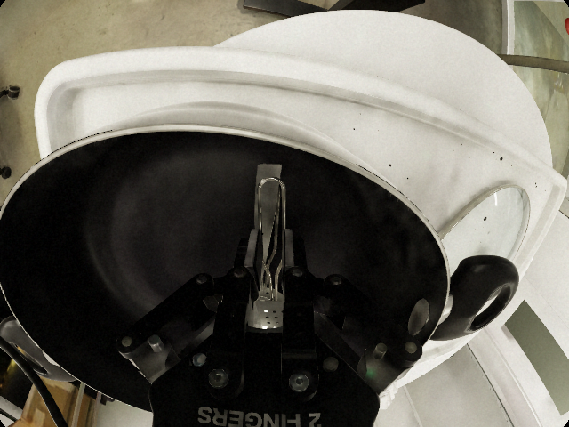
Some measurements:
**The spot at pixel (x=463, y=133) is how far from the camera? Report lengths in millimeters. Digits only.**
143

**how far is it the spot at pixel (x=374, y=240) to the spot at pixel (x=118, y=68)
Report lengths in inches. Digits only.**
7.8

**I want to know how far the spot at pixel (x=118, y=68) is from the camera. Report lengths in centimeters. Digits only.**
9.0

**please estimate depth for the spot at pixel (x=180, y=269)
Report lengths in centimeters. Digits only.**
18.8

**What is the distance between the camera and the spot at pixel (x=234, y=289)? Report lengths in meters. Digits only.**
0.107

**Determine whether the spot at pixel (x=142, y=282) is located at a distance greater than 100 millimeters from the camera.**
Yes.

